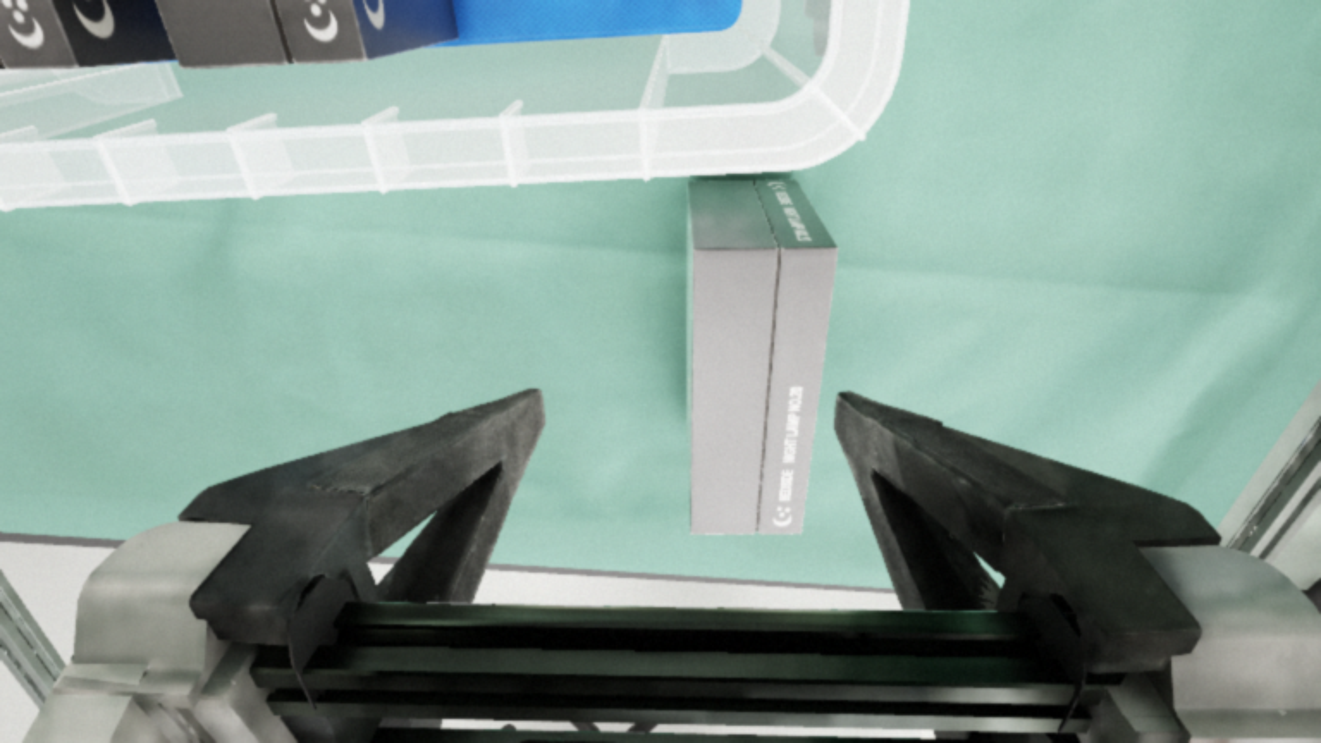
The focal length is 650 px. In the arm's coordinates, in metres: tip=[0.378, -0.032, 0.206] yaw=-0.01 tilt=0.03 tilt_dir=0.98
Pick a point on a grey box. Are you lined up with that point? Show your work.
Grey box: pixel (735, 222)
Spot straight below the gripper: (679, 190)
Gap right in the picture ≈ 0.021 m
Gap up in the picture ≈ 0.005 m (measured in the arm's xy plane; from this camera angle, the point appears below the landing spot)
Picture right, in the arm's axes = (cos(yaw), sin(yaw)) = (cos(-0.01), sin(-0.01)) = (1.000, -0.010)
Picture up, in the arm's axes = (-sin(yaw), cos(yaw)) = (0.010, 1.000)
Move = gap right * picture right + gap up * picture up = 0.021 * (1.000, -0.010) + 0.005 * (0.010, 1.000) = (0.021, 0.005) m
New position = tip + move = (0.378, -0.032) + (0.021, 0.005) = (0.399, -0.027) m
Distance to move = sqrt(0.021^2 + 0.005^2) = 0.022 m
Lined up (within 0.02 m)? 0.022 >= 0.02, so no
